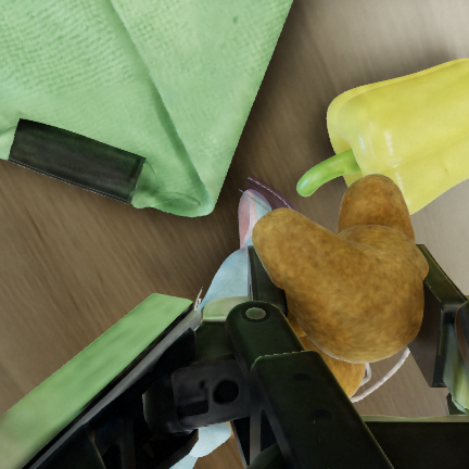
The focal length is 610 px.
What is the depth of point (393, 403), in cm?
27.7
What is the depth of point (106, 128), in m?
0.23
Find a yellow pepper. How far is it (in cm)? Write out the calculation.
Pixel: (425, 118)
Edge pixels: (389, 79), (424, 206)
Apparent size = √((424 − 389)² + (206 − 79)²) = 132 px
True size ≈ 4.5 cm
Depth = focal length × true size / apparent size = 610 × 4.5 / 132 = 20.8 cm
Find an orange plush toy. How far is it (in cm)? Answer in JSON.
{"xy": [365, 268], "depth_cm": 13.7}
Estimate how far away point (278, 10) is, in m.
0.20
